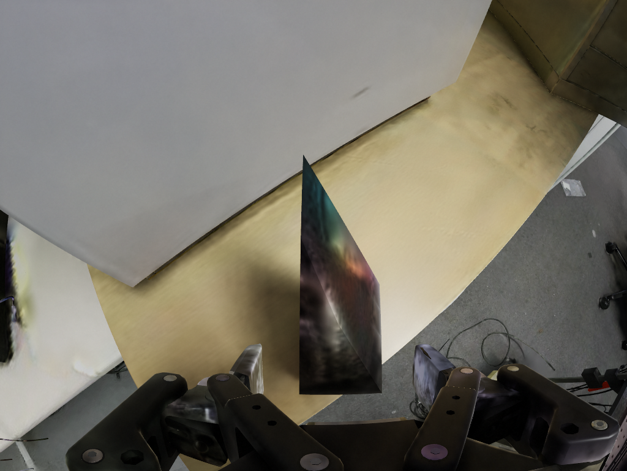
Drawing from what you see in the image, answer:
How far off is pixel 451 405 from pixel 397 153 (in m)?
0.272

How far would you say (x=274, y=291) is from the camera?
0.794 ft

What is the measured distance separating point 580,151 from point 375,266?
1.754 metres

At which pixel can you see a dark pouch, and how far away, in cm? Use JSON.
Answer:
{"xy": [326, 360], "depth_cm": 12.7}

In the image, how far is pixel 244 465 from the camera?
0.179 ft

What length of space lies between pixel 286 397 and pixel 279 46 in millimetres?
231

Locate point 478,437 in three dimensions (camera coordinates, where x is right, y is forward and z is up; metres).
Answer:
(0.057, 0.077, -0.070)

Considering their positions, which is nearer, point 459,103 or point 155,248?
point 155,248

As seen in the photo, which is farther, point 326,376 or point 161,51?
point 326,376

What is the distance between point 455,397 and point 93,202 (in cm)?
16.4

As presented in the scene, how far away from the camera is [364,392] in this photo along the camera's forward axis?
14.2 cm

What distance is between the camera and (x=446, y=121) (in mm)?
323

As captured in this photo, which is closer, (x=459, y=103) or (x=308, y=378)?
(x=308, y=378)

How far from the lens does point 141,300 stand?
0.234 meters

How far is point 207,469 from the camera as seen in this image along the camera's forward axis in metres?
0.181

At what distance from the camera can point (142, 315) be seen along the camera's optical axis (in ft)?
0.752

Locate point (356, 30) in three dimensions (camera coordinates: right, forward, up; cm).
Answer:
(2.4, 14.2, 11.5)

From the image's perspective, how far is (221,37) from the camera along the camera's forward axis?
3.92 inches
